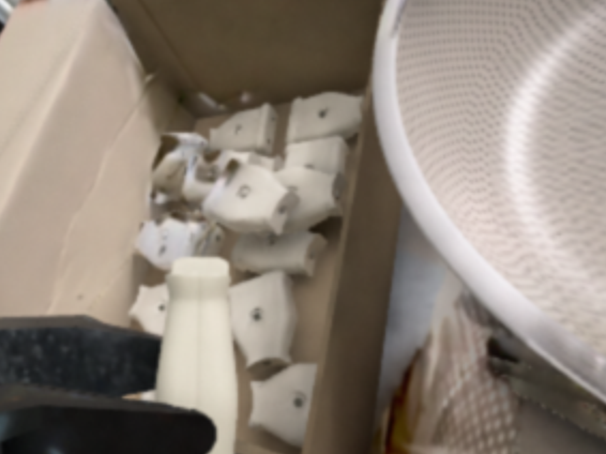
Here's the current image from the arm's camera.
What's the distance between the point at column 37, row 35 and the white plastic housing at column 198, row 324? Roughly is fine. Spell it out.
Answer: Twelve inches
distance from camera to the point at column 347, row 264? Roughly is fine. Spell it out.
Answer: Eight inches
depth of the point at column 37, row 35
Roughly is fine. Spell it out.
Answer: Twelve inches
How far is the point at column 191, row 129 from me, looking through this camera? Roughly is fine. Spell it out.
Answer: Fourteen inches
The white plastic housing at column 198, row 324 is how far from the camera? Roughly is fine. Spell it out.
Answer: Three inches
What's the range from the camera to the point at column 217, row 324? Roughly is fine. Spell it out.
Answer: Four inches
